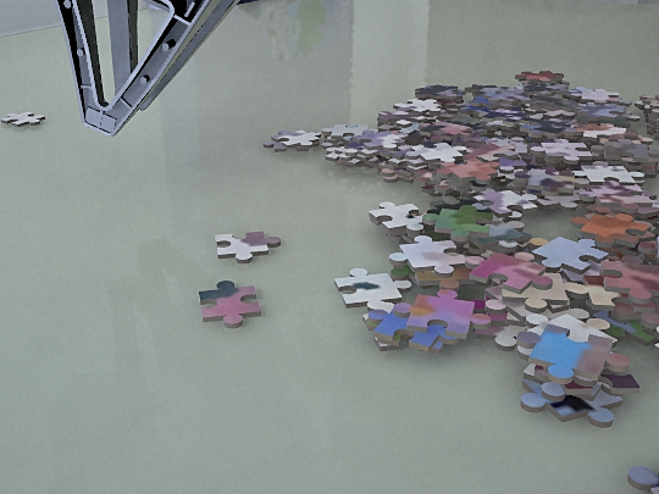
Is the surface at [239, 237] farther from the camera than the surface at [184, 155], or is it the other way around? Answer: The surface at [184, 155].
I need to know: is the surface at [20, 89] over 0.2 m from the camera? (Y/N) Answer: Y.
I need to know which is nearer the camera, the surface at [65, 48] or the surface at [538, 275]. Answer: The surface at [538, 275].
